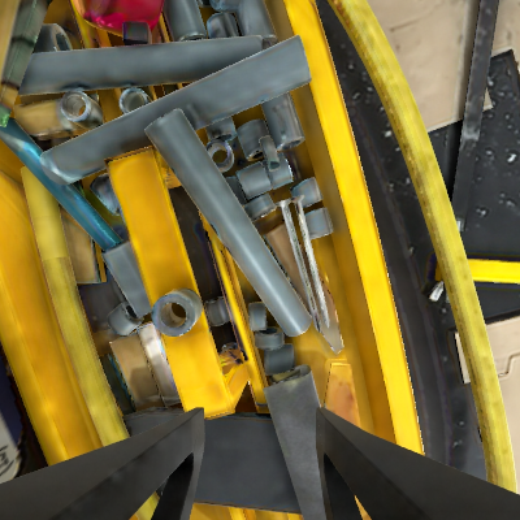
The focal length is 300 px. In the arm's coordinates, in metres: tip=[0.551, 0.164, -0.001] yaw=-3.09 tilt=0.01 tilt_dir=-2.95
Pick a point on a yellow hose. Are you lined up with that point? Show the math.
Yellow hose: at (424, 164)
Spot straight below the gripper: (263, 339)
Offset right in the image ≈ 0.081 m
Offset up in the image ≈ 0.100 m
Image right, in the arm's axes = (cos(yaw), sin(yaw)) = (cos(-3.09), sin(-3.09)) = (-0.999, -0.052)
Image up, in the arm's axes = (-sin(yaw), cos(yaw)) = (0.052, -0.999)
Move = offset right · image right + offset up · image up = 0.081 · (-0.999, -0.052) + 0.100 · (0.052, -0.999) = (-0.076, -0.104) m
Target = tip + move = (0.551, 0.164) + (-0.076, -0.104) = (0.475, 0.060) m
Distance to move = √((-0.076)² + (-0.104)²) = 0.129 m
Lined up (within 0.02 m)? 0.129 ≥ 0.02, so no
